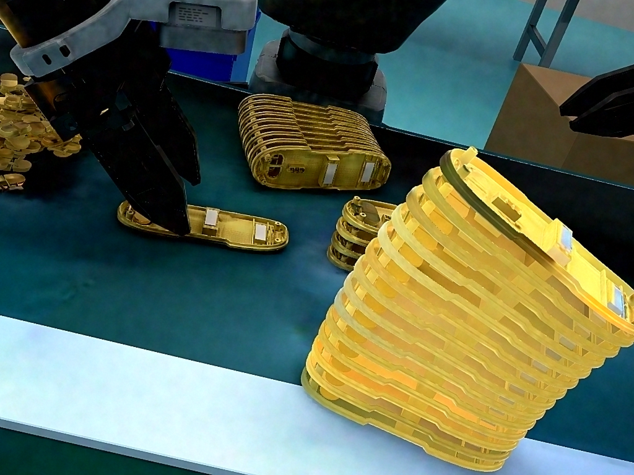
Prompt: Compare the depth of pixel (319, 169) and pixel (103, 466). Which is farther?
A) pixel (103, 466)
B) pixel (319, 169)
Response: B) pixel (319, 169)

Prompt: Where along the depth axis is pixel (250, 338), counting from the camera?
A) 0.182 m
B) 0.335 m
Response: B) 0.335 m

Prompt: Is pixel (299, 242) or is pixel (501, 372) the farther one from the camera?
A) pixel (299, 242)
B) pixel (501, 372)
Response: A) pixel (299, 242)

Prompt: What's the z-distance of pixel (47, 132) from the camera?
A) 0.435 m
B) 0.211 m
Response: A) 0.435 m

